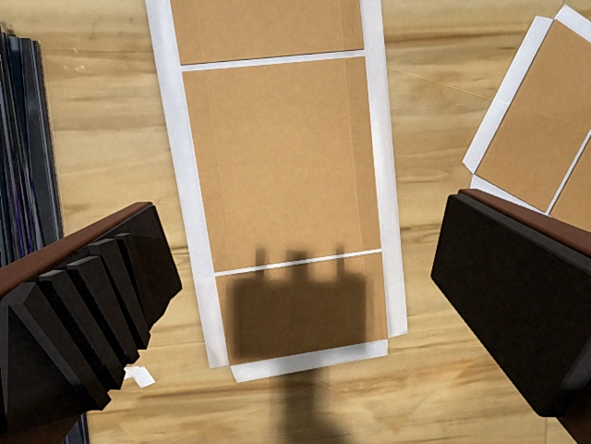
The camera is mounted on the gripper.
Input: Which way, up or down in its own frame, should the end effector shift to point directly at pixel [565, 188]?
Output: Down
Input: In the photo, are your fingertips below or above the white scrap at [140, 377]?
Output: Above
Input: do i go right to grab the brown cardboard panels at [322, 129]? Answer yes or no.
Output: Yes
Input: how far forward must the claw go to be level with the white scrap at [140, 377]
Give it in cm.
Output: ~11.4 centimetres
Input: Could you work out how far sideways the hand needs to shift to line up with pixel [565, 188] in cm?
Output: 32.1 centimetres to the right
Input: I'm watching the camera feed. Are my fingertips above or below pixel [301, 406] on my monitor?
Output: Above
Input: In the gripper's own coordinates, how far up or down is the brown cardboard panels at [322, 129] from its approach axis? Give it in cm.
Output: 1.5 centimetres up
